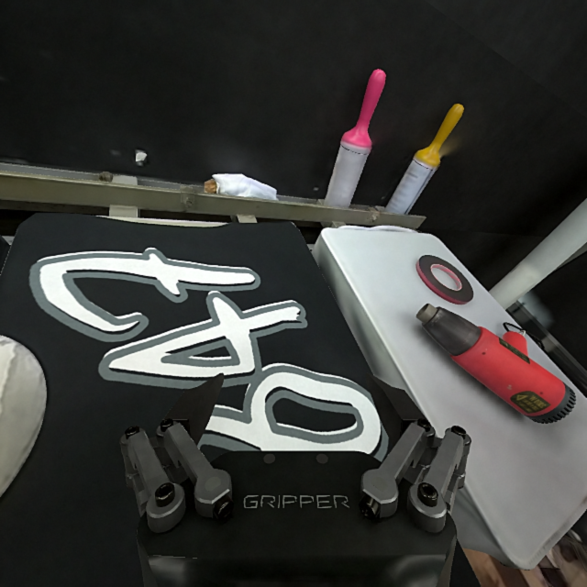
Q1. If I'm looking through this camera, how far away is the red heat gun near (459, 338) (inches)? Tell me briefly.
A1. About 15.1 inches from the camera.

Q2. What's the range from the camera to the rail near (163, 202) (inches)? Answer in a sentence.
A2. The depth is 17.5 inches.

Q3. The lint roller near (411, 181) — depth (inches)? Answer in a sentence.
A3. That's 26.2 inches.

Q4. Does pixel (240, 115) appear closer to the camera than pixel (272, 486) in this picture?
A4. No.

